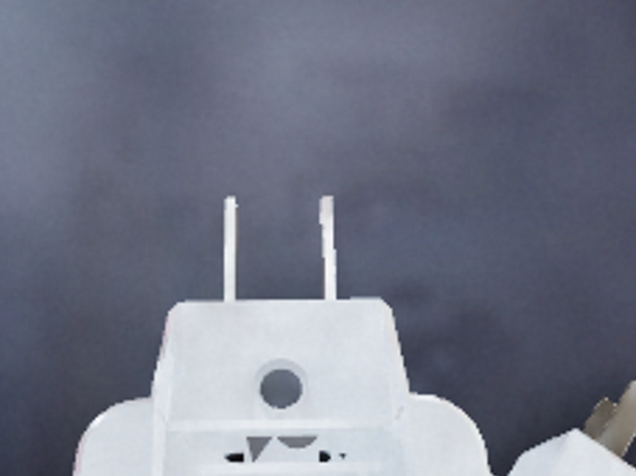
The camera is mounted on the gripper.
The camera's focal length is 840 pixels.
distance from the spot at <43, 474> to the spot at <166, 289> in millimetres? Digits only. 44
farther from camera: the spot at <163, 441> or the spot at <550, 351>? spot at <550, 351>
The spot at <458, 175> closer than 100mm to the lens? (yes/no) no
